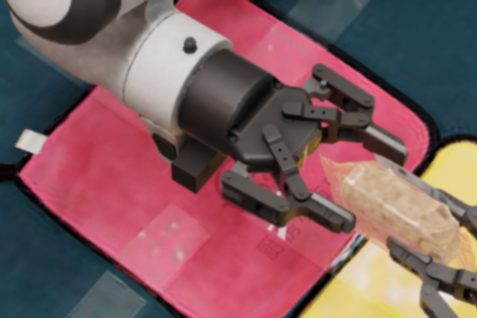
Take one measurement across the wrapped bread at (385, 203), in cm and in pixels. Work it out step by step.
Actual span ≈ 13.6 cm
Edges: (321, 164), (474, 259)
Apparent span = √((474 - 321)² + (259 - 164)²) = 180 px
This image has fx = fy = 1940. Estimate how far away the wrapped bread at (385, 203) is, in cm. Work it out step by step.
Depth = focal length × actual span / apparent span = 1940 × 13.6 / 180 = 146.6 cm
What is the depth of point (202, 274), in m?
1.700
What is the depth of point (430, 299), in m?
1.441
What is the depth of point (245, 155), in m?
1.501
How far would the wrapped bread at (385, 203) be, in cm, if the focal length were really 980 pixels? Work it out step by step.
Depth = focal length × actual span / apparent span = 980 × 13.6 / 180 = 74.0 cm
